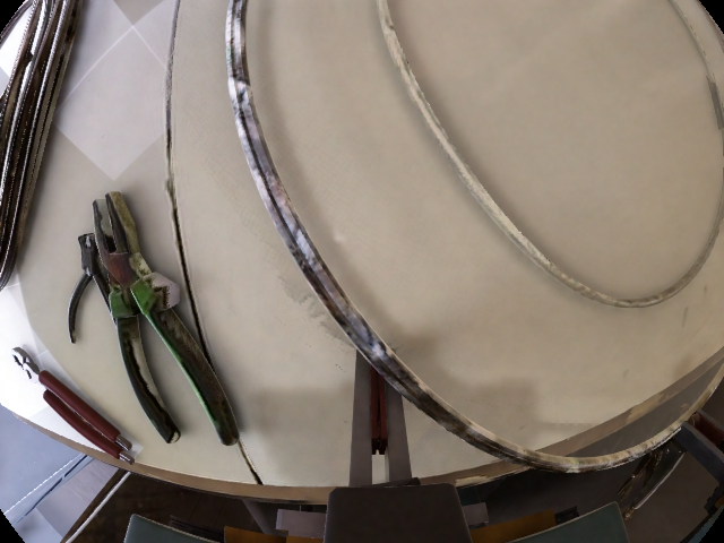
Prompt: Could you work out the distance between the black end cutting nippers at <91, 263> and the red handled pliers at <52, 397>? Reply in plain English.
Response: The 3D distance between the black end cutting nippers at <91, 263> and the red handled pliers at <52, 397> comes to 178 millimetres.

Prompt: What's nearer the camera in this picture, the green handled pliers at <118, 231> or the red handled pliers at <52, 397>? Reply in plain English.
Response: Between the green handled pliers at <118, 231> and the red handled pliers at <52, 397>, the one more in the foreground is the green handled pliers.

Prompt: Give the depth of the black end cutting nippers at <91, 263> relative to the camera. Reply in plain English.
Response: The estimated depth of the black end cutting nippers at <91, 263> from the camera is 124 millimetres.

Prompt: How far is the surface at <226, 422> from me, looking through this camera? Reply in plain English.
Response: The range from the camera to the surface at <226, 422> is 138 millimetres.

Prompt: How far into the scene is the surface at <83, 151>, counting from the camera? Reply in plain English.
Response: In this image, the depth of the surface at <83, 151> is roughly 120 millimetres.

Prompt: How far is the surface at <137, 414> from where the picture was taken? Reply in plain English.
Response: The z-distance from the camera to the surface at <137, 414> is 156 millimetres.

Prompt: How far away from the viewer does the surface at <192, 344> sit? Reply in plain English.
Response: The camera is separated from the surface at <192, 344> by 134 millimetres.

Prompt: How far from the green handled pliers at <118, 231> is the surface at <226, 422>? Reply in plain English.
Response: The direct distance between the surface at <226, 422> and the green handled pliers at <118, 231> works out to 118 millimetres.

